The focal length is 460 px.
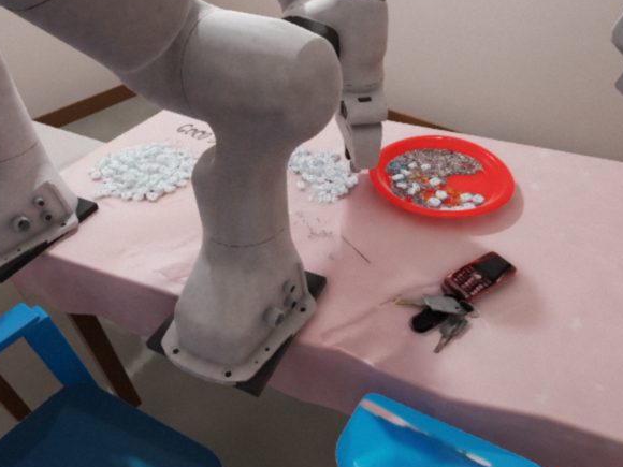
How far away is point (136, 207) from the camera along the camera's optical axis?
33.71 inches

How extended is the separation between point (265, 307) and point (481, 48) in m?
1.722

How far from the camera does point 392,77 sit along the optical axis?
221.2 cm

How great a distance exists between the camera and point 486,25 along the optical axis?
1806mm

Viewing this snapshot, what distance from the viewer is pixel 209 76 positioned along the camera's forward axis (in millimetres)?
400

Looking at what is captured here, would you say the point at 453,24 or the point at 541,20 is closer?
the point at 541,20

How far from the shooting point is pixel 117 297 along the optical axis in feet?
2.528

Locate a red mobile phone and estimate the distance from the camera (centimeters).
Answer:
(495, 270), 68.8 centimeters

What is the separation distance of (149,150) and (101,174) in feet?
0.350

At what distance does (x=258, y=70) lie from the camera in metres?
0.379

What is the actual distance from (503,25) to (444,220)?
53.10 inches

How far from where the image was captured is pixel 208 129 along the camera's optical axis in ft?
3.490

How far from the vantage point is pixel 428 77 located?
2092 millimetres

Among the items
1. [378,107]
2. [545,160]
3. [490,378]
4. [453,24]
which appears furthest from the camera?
[453,24]

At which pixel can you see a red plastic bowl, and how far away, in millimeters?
(489,177), 884 millimeters

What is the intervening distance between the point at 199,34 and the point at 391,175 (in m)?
0.561

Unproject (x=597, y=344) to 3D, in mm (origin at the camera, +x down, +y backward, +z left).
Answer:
(147, -605, -379)

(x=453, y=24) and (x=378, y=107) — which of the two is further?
(x=453, y=24)

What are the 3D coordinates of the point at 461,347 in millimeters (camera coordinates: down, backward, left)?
(151, -607, -198)
